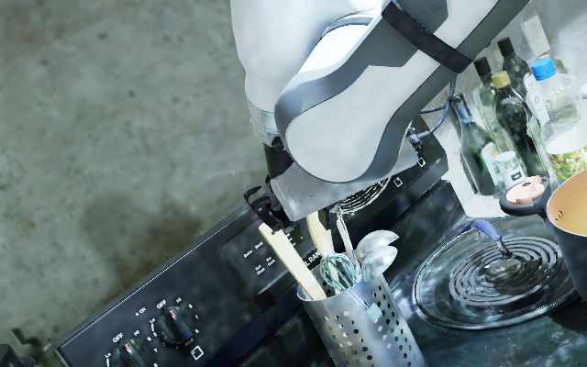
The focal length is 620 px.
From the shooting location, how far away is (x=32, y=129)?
2.933 ft

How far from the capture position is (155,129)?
39.47 inches

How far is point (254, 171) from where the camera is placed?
1107mm

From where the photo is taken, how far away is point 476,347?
0.886 meters

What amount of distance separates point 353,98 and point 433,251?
2.687ft

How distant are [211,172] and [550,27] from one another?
1.101 metres

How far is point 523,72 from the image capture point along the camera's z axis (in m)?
1.493

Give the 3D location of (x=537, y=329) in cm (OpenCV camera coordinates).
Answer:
(33.5, 20.1, 85.9)

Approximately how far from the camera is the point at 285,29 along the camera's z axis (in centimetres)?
50.1

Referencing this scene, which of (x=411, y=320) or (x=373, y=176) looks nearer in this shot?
(x=373, y=176)

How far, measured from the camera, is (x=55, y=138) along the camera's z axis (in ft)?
2.991

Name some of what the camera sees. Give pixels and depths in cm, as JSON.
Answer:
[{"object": "steel ladle", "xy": [383, 261], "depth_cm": 79.0}, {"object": "wooden utensil", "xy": [302, 272], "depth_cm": 87.1}]

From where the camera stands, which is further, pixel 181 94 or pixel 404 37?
pixel 181 94

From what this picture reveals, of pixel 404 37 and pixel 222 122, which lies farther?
pixel 222 122

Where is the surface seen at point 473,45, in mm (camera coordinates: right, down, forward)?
(106, -81, 368)

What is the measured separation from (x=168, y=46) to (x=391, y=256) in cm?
51.1

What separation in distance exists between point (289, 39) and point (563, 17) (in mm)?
1449

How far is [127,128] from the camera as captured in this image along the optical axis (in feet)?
3.202
